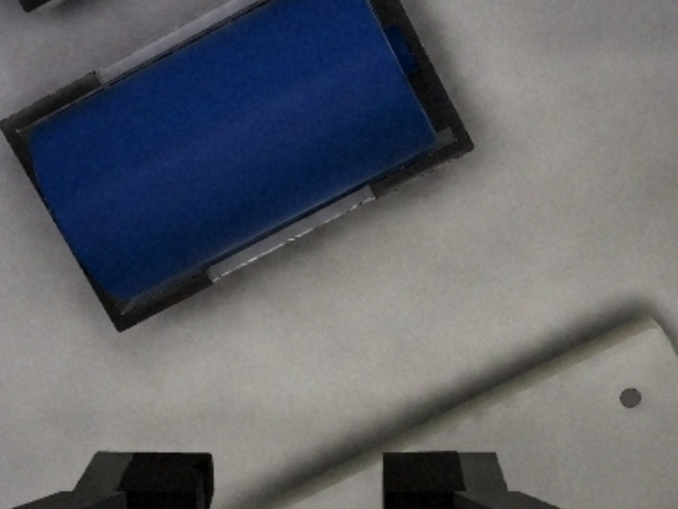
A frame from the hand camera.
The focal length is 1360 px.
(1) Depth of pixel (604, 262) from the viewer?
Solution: ~0.242 meters.
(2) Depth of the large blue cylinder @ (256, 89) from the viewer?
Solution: ~0.206 meters.
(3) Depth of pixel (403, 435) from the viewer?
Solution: ~0.248 meters.
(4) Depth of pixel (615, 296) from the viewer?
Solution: ~0.243 meters.
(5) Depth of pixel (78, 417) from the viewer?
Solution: ~0.250 meters.
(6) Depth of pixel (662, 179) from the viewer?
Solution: ~0.239 meters.
